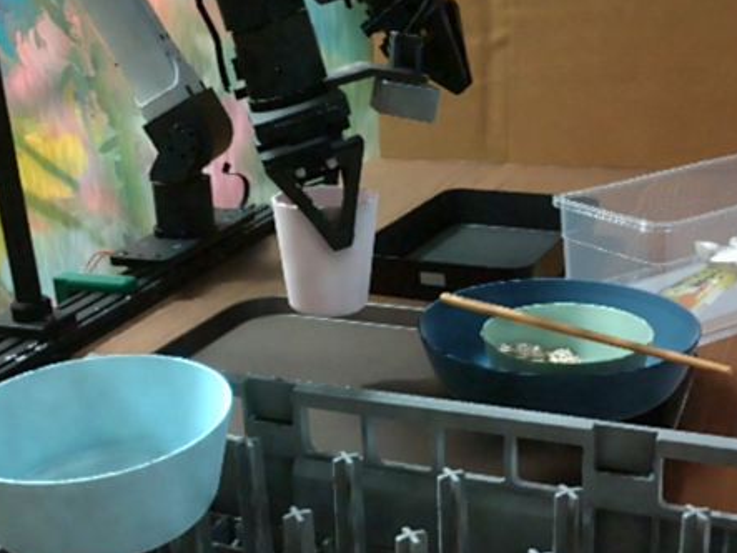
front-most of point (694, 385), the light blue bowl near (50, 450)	the light blue bowl near (50, 450)
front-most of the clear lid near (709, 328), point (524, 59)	the clear lid near (709, 328)
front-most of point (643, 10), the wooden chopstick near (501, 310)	the wooden chopstick near (501, 310)
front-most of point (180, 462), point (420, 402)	point (180, 462)
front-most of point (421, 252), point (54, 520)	point (54, 520)
